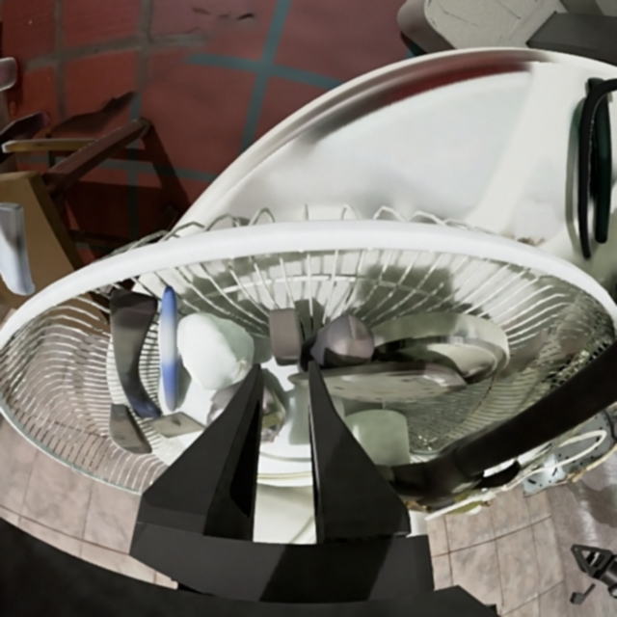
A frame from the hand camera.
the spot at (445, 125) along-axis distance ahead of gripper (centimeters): 4.3
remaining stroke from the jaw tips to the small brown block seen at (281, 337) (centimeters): 1.2
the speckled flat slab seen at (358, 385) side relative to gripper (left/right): right
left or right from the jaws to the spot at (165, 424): left
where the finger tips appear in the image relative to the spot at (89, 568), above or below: above
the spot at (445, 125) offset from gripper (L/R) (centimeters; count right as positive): 6.4
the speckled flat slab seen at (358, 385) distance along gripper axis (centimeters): 1.5
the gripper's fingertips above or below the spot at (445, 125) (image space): below
